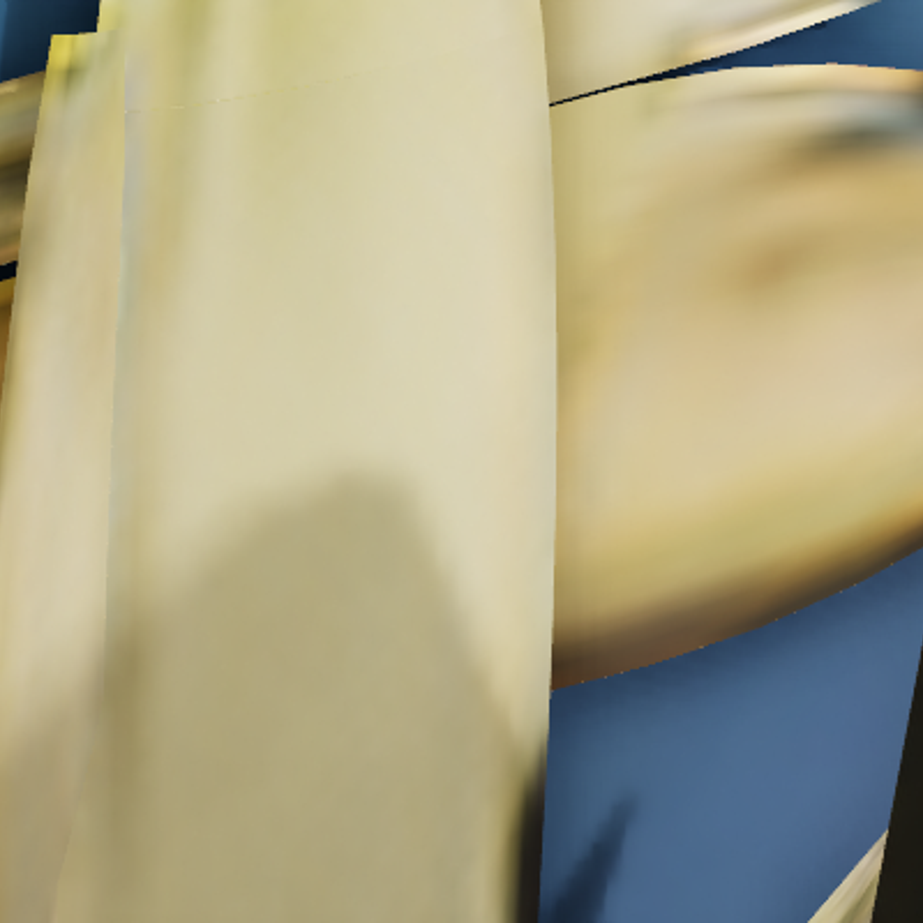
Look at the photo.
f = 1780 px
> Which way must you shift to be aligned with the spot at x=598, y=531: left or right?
right
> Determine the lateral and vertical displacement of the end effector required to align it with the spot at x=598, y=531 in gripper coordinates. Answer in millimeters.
right by 17 mm, then down by 12 mm
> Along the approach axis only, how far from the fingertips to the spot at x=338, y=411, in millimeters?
about 35 mm
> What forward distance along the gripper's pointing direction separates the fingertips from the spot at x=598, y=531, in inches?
about 1.5 in
